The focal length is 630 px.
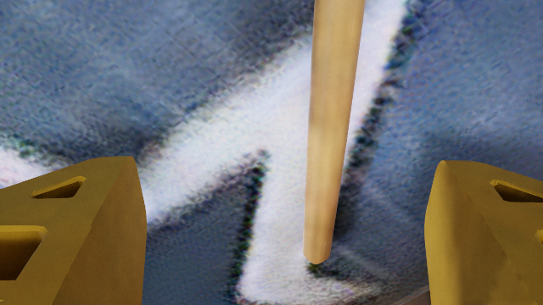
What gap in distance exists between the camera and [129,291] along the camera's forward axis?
0.079 meters

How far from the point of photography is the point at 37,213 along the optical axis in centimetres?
6.5

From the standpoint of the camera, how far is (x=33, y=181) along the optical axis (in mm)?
73

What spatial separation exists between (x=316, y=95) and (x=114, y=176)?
0.095 feet

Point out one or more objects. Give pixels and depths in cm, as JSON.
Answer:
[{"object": "wooden chopstick", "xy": [334, 74], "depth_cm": 8.1}]

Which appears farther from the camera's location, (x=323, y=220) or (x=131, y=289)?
(x=323, y=220)

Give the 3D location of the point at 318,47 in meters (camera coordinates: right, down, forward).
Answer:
(0.006, -0.013, 0.080)

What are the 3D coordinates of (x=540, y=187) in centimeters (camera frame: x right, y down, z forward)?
(3.1, 0.4, 7.2)

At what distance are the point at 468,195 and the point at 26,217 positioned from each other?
0.156 ft

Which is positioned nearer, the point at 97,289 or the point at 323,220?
the point at 97,289

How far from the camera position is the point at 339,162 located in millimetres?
93

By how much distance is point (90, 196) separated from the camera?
6.9 centimetres

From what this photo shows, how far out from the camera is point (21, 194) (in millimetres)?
69

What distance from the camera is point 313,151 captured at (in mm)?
92

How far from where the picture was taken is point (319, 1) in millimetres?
75
